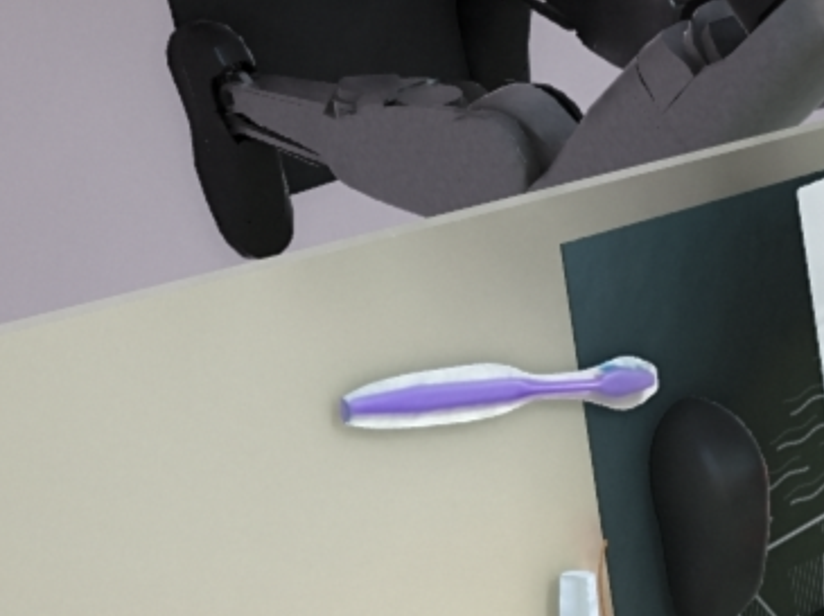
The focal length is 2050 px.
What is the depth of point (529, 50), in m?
1.937
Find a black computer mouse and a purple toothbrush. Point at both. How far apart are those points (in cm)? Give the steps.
Black computer mouse: at (712, 583), depth ≈ 108.0 cm
Purple toothbrush: at (421, 393), depth ≈ 95.9 cm
Offset across the image ≈ 17.0 cm
Depth offset = 108.0 - 95.9 = 12.1 cm
Straight-line distance = √(offset across the image² + depth offset²) = √(17.0² + 12.1²) = 20.9 cm
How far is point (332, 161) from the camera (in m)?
1.605
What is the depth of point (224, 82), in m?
1.690
